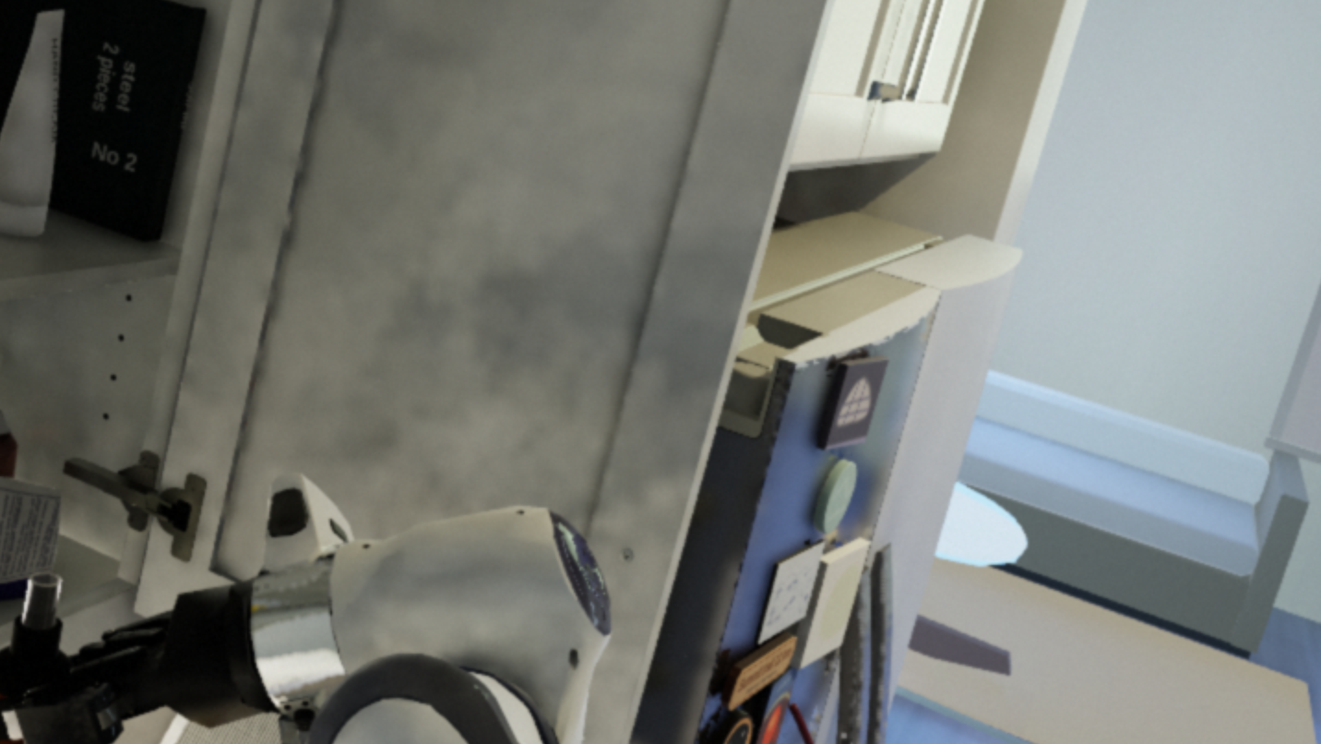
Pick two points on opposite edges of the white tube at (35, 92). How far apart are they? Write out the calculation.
Actual size ≈ 15.5 cm
Opposite edges: (10, 234), (51, 11)
Size in pixels = sqrt((51 - 10)^2 + (234 - 11)^2) = 227 px
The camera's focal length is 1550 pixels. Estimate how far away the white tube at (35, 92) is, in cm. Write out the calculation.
Distance = focal length * actual size / size in pixels = 1550 * 15.5 / 227 = 105.8 cm
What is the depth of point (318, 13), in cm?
104.7
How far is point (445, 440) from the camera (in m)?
1.032
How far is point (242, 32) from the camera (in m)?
1.085
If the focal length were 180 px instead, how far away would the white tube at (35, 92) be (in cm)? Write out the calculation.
Distance = focal length * actual size / size in pixels = 180 * 15.5 / 227 = 12.3 cm
